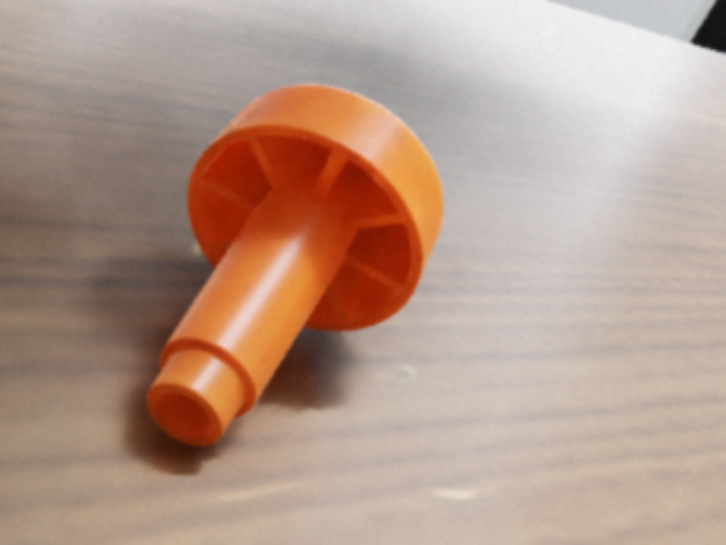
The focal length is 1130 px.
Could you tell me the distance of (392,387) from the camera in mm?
162

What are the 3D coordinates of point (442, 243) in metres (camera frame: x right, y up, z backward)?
(0.015, 0.006, -0.215)

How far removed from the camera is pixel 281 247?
139mm

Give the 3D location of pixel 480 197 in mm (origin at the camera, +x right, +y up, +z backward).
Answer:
(25, 16, -247)

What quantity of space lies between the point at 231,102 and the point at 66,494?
0.419ft

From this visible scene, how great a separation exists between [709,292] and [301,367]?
13.5 cm

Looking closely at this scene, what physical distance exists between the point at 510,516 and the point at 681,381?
74 mm

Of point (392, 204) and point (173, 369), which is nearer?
point (173, 369)

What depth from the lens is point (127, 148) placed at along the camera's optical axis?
188 millimetres

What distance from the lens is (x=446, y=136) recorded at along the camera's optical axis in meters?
0.273

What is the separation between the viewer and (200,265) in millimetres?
166

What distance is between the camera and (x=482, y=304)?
200mm

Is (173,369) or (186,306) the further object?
(186,306)

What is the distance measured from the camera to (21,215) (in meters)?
0.154

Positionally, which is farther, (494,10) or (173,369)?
(494,10)

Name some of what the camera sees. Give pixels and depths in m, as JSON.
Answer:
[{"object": "orange toy", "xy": [365, 202], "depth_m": 0.150}]

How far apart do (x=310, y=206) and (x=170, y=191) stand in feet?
0.144

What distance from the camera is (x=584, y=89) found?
38.6cm
